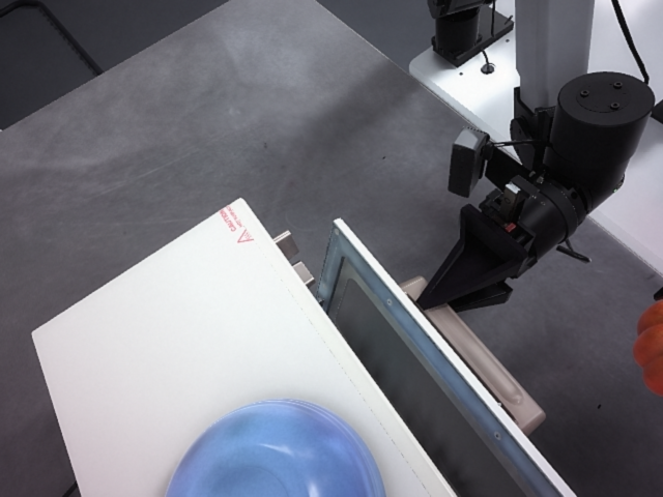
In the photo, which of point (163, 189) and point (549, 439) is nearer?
point (549, 439)

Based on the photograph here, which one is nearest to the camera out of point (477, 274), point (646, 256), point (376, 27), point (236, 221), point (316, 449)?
point (316, 449)

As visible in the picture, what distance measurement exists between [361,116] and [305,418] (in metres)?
0.520

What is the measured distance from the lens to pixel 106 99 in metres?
0.818

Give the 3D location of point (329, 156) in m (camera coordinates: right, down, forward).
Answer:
(-0.002, -0.132, 0.666)

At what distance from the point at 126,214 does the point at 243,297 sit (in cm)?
41.5

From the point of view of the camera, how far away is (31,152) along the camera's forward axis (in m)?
0.788

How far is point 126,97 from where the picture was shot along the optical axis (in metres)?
0.810

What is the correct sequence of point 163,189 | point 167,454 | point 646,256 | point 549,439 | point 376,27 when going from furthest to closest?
point 376,27 → point 163,189 → point 646,256 → point 549,439 → point 167,454

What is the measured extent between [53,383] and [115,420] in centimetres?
6.4

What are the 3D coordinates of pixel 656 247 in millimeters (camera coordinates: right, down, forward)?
(362, -1, 517)

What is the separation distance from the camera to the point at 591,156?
1.124 ft

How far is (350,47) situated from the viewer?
0.766m

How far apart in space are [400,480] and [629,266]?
39.3 cm

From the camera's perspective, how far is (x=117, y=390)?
0.337 metres

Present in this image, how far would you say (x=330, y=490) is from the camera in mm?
237

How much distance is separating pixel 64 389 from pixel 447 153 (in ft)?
1.683

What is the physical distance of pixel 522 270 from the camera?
36.4 centimetres

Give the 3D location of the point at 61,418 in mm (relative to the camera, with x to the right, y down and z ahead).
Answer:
(-194, 123, 334)

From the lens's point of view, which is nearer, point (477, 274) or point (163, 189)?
point (477, 274)

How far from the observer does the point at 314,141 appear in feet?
2.247

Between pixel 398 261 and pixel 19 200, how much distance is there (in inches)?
24.08

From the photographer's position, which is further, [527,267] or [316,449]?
[527,267]
